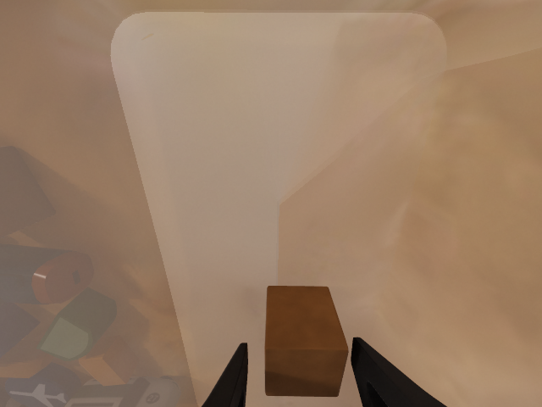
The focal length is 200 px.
[request] distance from camera to the brown block near (318,369)? [millimeters]
[reply] 75
[request] distance from camera to point (269,352)? [millimeters]
[reply] 72
[request] distance from camera to point (310,344)? [millimeters]
[reply] 72
[request] distance from camera to point (413,386)? [millimeters]
[reply] 60
